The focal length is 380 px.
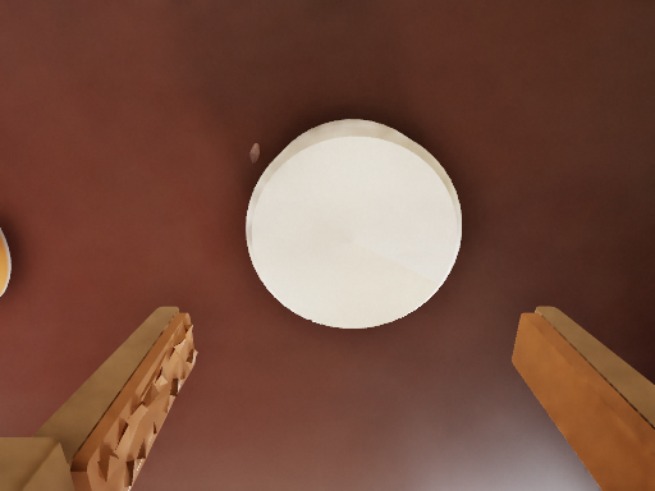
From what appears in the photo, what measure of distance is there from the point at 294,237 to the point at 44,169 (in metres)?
0.078

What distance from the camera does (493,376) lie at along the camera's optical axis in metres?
0.131

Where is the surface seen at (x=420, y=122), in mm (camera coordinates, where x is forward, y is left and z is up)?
(101, -25, 33)

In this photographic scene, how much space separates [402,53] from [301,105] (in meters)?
0.028

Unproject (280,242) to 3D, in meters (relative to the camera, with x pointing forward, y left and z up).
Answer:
(0.089, 0.011, 0.001)

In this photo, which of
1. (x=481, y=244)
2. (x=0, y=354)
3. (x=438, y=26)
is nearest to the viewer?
(x=438, y=26)

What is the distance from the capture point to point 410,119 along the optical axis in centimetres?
10.1

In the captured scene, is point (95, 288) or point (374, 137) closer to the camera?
point (374, 137)

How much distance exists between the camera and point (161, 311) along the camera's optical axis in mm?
75

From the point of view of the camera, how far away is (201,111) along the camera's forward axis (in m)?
0.102

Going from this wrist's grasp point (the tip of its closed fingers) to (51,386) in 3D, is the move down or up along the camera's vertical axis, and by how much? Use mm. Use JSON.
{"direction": "down", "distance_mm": 32}

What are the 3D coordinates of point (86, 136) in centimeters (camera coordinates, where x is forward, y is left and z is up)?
(10.5, 6.6, 3.0)

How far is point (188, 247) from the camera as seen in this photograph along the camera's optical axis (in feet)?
0.382

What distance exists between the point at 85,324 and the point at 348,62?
117 millimetres

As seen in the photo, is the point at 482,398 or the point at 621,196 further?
the point at 482,398

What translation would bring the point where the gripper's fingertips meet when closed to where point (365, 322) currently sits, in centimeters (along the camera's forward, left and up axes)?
(1.8, -0.4, -0.1)

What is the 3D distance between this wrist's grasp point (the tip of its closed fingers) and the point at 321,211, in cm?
2.8

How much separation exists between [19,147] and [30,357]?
0.243 ft

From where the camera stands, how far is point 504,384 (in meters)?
0.132

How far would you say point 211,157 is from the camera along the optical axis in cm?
10.6

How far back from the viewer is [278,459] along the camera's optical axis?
0.489ft

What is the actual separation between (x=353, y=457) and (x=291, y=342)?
5.7 centimetres

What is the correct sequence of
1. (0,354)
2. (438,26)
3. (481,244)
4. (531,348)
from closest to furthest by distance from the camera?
(531,348) → (438,26) → (481,244) → (0,354)

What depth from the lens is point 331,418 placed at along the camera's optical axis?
0.460 feet

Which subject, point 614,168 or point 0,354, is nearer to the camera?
point 614,168

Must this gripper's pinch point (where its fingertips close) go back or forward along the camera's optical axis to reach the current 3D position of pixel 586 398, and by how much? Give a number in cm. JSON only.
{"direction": "back", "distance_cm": 2.2}
